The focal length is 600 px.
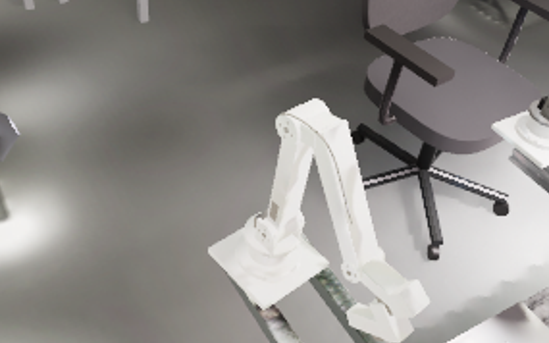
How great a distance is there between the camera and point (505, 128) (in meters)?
1.19

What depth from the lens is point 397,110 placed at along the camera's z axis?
177.0 centimetres

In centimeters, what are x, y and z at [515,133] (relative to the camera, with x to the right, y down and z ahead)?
(47.2, -7.3, 117.6)

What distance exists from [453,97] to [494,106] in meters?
0.12

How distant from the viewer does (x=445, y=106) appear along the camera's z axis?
1781mm

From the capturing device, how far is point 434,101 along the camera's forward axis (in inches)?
70.70

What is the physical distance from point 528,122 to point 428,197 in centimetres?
87.6

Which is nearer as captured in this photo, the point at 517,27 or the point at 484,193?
the point at 517,27

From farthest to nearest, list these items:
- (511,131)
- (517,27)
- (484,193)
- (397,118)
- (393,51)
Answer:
(484,193), (517,27), (397,118), (393,51), (511,131)

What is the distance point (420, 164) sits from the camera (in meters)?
2.09

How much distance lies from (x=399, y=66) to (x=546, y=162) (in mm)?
588

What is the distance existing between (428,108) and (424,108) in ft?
0.04

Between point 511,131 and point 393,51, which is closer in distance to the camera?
point 511,131

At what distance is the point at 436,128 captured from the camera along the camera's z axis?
1703 millimetres

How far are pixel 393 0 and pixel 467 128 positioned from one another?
434 millimetres

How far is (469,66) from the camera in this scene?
6.407 feet

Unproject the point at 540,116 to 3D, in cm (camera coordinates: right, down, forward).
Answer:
(50.1, -10.3, 113.3)

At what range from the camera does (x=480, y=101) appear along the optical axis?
5.969 feet

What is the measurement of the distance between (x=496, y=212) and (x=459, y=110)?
0.56 metres

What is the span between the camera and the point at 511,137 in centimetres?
116.6

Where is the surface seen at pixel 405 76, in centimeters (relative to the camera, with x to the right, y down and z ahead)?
(41.0, -29.8, 187.7)

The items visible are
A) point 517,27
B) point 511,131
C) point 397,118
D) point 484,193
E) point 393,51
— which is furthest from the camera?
point 484,193

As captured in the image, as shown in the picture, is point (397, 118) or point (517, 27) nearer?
point (397, 118)
